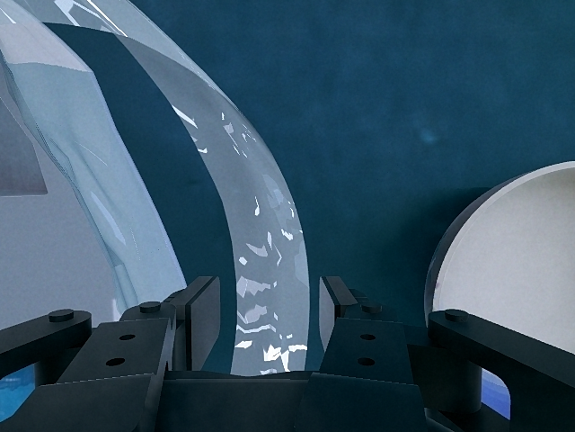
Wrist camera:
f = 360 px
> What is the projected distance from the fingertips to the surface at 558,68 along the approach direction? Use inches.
2.6 in
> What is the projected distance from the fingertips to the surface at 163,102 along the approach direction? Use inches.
2.6 in
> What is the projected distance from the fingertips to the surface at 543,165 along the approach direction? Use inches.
2.6 in
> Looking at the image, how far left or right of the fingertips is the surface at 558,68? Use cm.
14.7 cm to the right
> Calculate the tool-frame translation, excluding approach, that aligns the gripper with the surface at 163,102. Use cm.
5.8 cm to the left / 8.8 cm up
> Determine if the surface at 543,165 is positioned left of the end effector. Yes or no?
no
